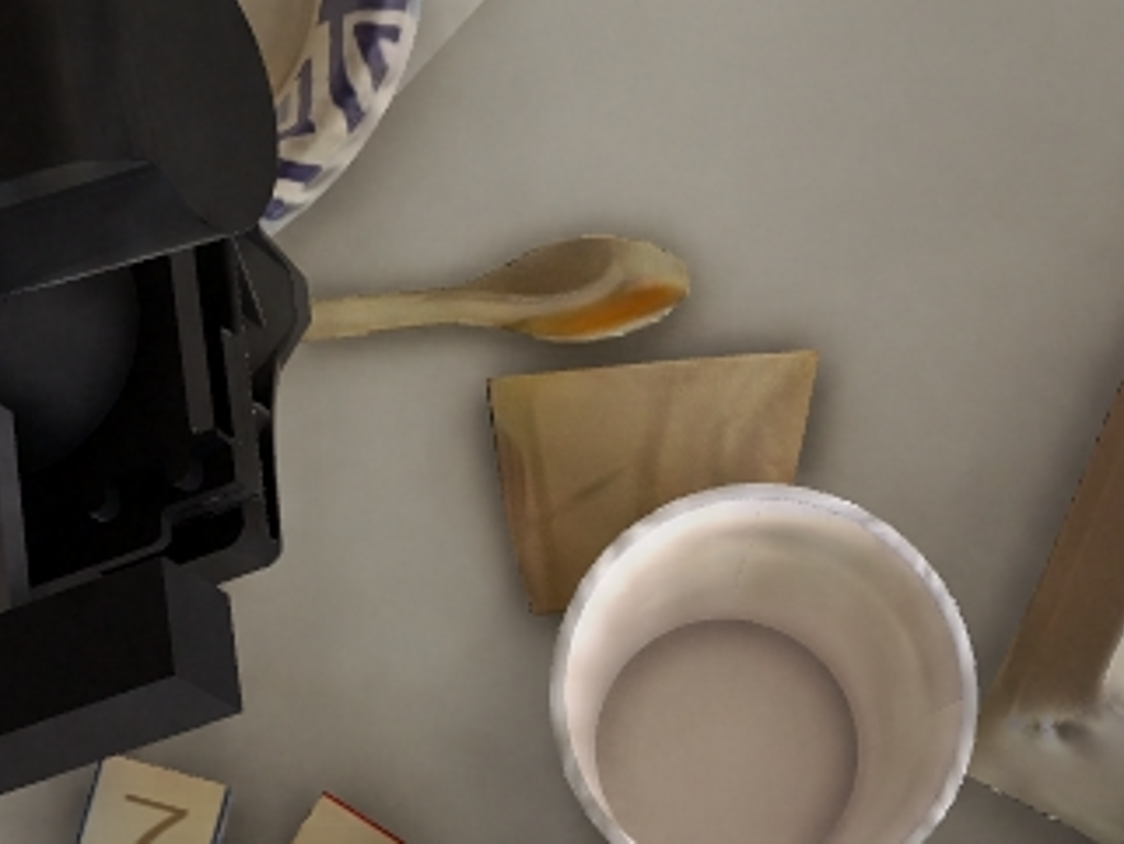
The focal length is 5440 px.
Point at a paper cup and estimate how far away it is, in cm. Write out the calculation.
Pixel: (751, 614)
Endpoints: (553, 663), (972, 663)
Span in the image = 972 - 553 = 419 px
Real span: about 8.8 cm
Depth = focal length * real span / span in the image = 5440 * 8.8 / 419 = 114.3 cm
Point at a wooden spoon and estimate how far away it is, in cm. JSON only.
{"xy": [621, 302], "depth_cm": 126.6}
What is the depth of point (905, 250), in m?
1.27
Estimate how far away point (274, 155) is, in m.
1.03
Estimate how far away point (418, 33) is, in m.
1.28
